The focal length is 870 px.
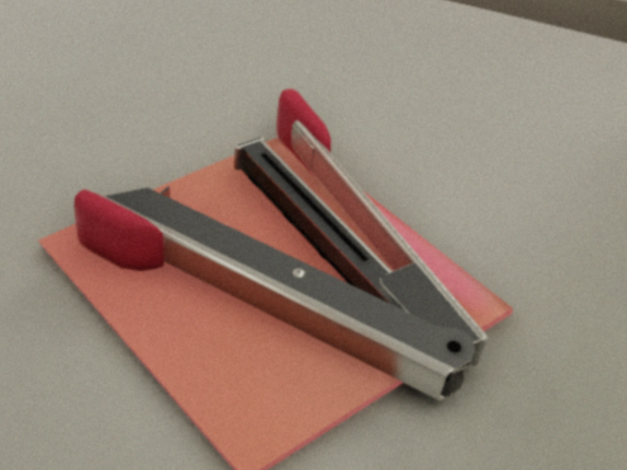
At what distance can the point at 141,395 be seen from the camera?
179mm

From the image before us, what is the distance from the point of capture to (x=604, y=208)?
23.8 cm

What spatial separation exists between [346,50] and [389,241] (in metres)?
0.11

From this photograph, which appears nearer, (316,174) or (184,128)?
(316,174)

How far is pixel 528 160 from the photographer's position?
252 mm

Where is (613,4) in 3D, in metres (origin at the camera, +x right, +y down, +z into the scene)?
(0.113, -0.087, 0.327)

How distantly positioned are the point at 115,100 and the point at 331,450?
0.438 feet

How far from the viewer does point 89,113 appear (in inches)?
9.90

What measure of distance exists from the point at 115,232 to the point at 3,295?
0.098 ft

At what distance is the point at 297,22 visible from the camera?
0.30 metres

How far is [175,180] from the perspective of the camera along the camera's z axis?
227 mm

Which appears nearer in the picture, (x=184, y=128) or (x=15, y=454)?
(x=15, y=454)

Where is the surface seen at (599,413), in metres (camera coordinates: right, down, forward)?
(0.061, 0.038, 0.185)

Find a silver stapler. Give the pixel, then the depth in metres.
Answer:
[404, 335], 0.179 metres

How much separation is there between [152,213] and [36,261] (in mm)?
32

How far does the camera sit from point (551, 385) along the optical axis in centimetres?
18.9

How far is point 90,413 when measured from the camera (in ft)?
0.57
